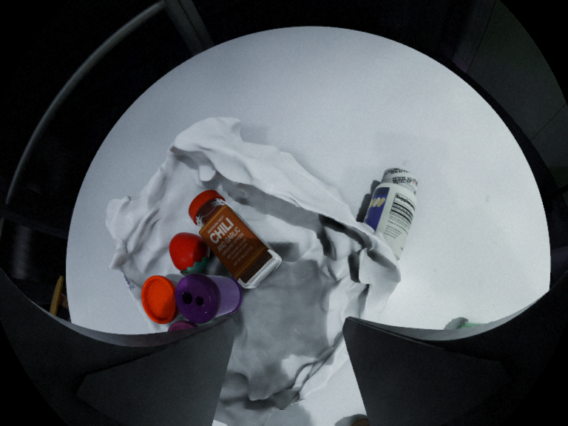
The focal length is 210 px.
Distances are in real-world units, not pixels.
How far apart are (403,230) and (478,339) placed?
0.157 m

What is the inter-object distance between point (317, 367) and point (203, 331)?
148 millimetres

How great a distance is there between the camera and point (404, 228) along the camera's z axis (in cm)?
16.3

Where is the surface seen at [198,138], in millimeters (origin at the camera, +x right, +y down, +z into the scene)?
(-79, -69, 174)

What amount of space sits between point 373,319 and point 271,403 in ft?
0.419

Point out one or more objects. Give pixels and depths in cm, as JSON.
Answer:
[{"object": "spice jar", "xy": [260, 262], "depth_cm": 17.7}]

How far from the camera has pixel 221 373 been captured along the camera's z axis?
70 mm

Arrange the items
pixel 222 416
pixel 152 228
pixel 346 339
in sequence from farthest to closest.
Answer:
pixel 152 228
pixel 222 416
pixel 346 339

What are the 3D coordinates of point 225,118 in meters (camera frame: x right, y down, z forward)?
(-0.062, -0.100, 0.200)

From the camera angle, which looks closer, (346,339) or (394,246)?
(346,339)

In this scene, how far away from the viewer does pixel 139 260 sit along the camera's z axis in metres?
0.208

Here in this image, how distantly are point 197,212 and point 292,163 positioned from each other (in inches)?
4.38

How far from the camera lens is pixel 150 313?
171mm

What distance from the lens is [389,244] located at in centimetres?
15.9

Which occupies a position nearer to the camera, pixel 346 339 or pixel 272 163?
pixel 346 339

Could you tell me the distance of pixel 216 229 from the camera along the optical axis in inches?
7.61

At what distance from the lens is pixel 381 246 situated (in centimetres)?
13.6

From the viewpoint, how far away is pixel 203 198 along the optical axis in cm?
20.7
